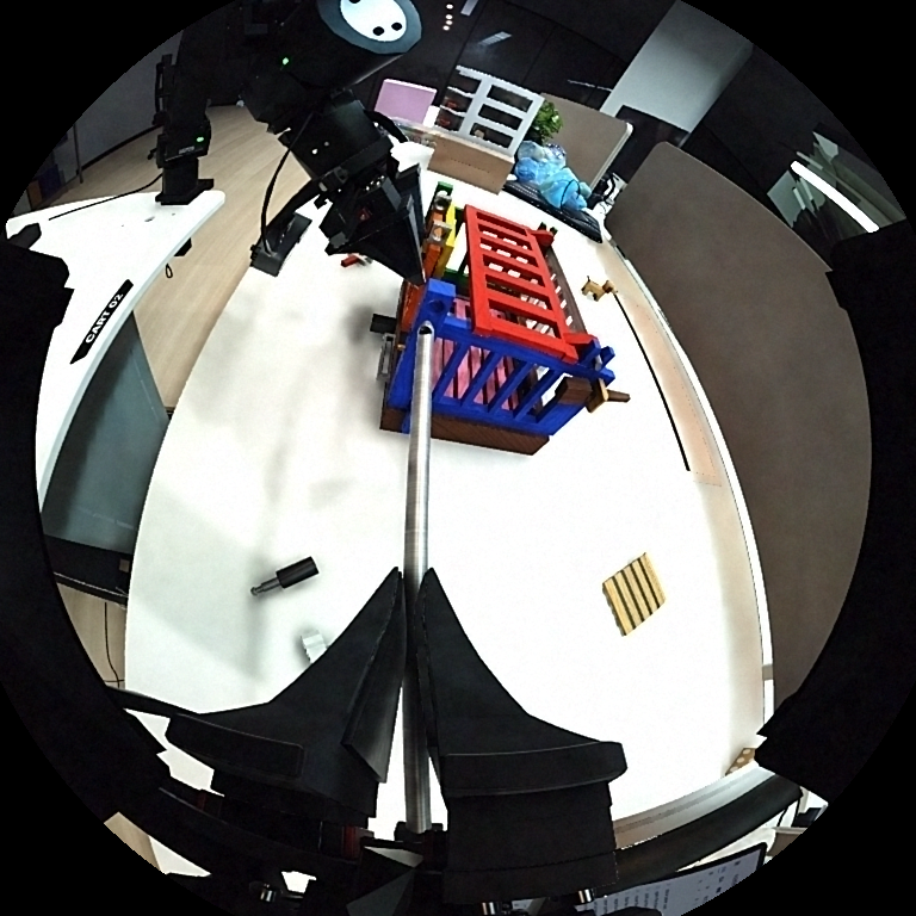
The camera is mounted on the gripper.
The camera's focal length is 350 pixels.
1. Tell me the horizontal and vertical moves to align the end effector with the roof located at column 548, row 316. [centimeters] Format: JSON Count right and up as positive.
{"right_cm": 7.6, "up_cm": 7.2}
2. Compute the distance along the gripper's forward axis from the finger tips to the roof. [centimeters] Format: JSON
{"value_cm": 15.3}
